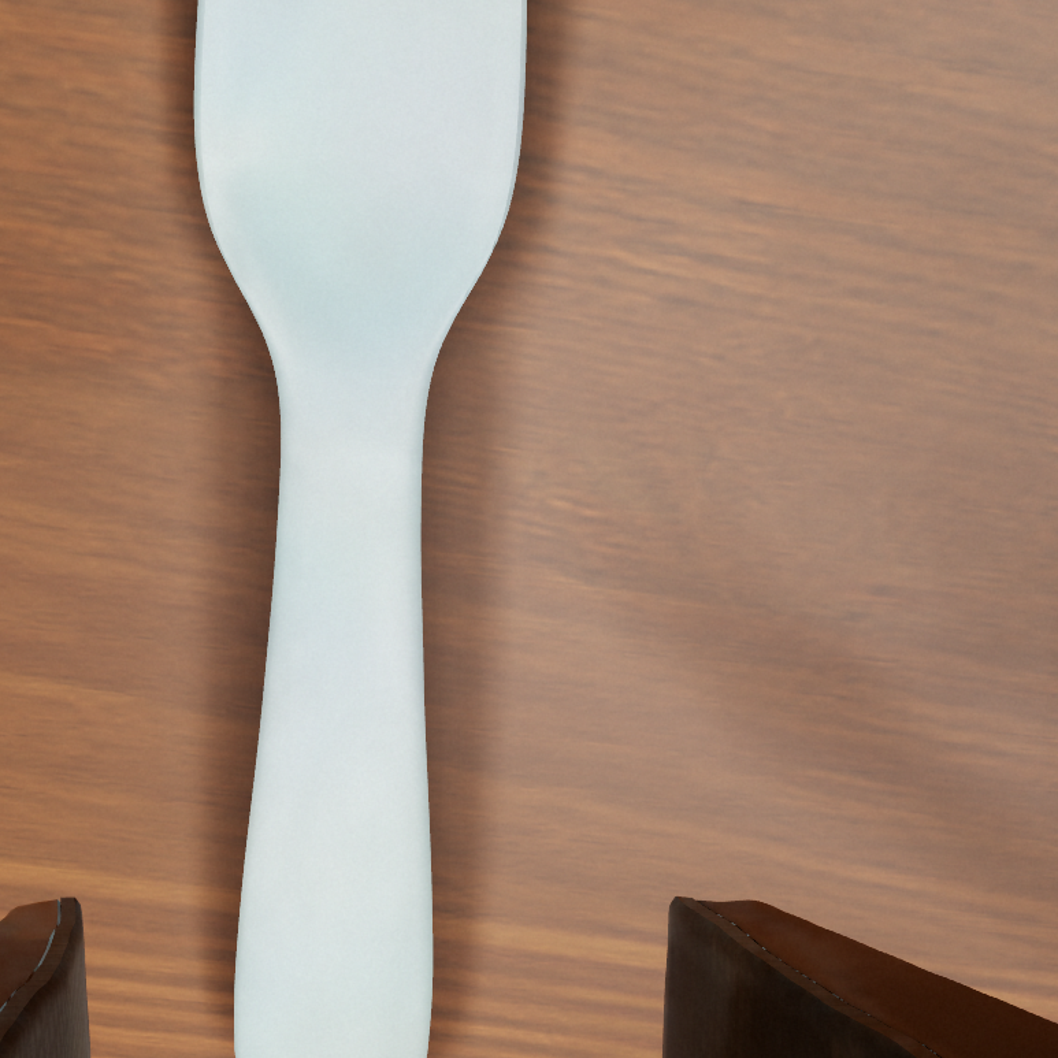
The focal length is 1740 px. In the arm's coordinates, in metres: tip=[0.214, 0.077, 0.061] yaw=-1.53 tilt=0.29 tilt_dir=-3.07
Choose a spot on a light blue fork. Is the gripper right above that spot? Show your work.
Light blue fork: pixel (367, 71)
Where the gripper would land: (356, 499)
Offset right in the picture: about 0.000 m
Offset up in the picture: about 0.035 m
Picture right, in the arm's axes = (cos(yaw), sin(yaw)) = (cos(-1.53), sin(-1.53)) = (0.041, -0.999)
Picture up, in the arm's axes = (-sin(yaw), cos(yaw)) = (0.999, 0.041)
Move = offset right * picture right + offset up * picture up = 0.000 * (0.041, -0.999) + 0.035 * (0.999, 0.041) = (0.035, 0.001) m
New position = tip + move = (0.214, 0.077) + (0.035, 0.001) = (0.249, 0.078) m
Length of the move = sqrt(0.035^2 + 0.001^2) = 0.035 m
Lined up (within 0.02 m)? 0.035 >= 0.02, so no
